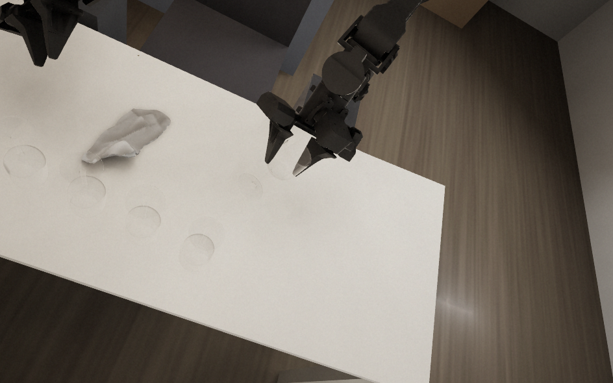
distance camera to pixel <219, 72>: 1.2 m
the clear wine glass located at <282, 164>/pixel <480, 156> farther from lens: pixel <480, 156>
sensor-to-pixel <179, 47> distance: 1.2 m
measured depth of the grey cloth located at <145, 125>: 0.8 m
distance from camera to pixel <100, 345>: 1.2 m
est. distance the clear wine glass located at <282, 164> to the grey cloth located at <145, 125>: 0.3 m
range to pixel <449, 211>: 2.0 m
